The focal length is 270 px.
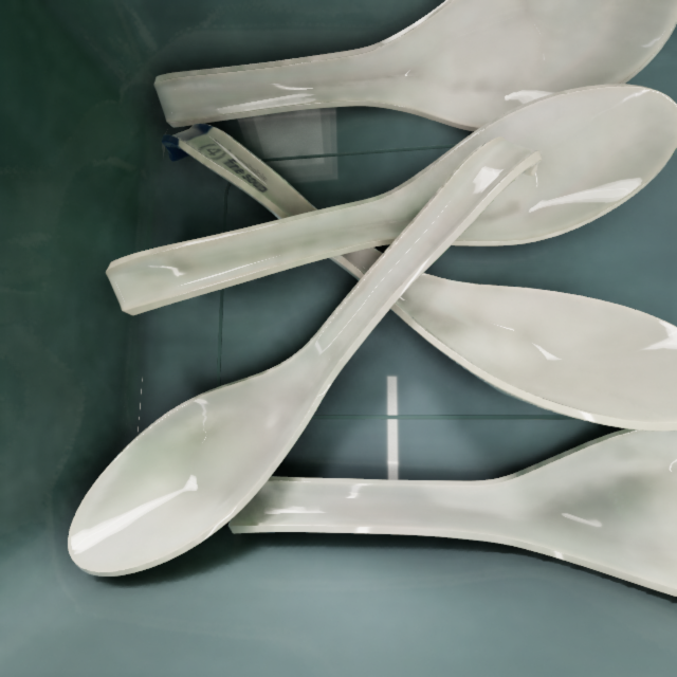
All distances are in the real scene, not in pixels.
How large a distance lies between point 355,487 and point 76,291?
0.105 m

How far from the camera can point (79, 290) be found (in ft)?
0.281

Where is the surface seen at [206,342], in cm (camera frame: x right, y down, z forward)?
(-4.9, 0.1, 10.1)

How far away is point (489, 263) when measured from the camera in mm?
96

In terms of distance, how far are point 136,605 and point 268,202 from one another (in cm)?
11.3

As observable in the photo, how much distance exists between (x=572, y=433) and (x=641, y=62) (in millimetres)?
107

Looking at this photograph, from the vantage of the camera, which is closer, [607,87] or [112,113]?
[607,87]

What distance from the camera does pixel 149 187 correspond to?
0.355 ft

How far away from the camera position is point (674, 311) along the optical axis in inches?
3.51

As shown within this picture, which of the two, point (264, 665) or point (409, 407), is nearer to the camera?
point (264, 665)

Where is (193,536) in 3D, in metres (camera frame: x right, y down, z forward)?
(-0.037, 0.050, 0.069)

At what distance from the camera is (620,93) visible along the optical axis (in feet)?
0.242

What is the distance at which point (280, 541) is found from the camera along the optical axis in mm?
82

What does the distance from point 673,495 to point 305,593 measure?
4.05 inches

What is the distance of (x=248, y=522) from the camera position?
7.8 centimetres

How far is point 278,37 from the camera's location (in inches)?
3.83

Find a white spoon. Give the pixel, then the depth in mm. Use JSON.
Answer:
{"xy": [611, 353], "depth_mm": 70}
